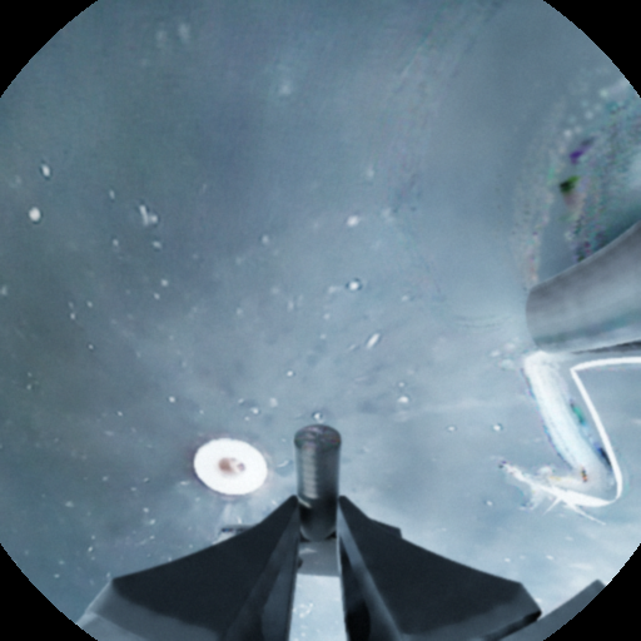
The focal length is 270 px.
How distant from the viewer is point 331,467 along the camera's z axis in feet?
0.23

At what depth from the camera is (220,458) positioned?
18.1cm

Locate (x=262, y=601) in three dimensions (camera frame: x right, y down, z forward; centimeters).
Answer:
(-1.0, 4.7, 2.7)

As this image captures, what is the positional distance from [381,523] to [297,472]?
64 mm

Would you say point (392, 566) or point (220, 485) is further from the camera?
point (220, 485)

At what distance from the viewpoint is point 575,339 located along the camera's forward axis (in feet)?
0.15

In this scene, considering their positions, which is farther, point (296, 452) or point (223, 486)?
point (223, 486)

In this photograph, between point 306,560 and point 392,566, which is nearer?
point 392,566

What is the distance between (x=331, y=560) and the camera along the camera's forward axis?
3.28 inches

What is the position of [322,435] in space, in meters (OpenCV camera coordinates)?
(0.001, 0.034, 0.075)

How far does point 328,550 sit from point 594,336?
114 millimetres

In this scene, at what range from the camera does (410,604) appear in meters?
0.02

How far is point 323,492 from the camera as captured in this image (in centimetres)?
7.0

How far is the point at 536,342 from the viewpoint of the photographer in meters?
0.06

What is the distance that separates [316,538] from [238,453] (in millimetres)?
124

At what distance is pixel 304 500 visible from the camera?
73 mm

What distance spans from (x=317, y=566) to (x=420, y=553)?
0.09 meters
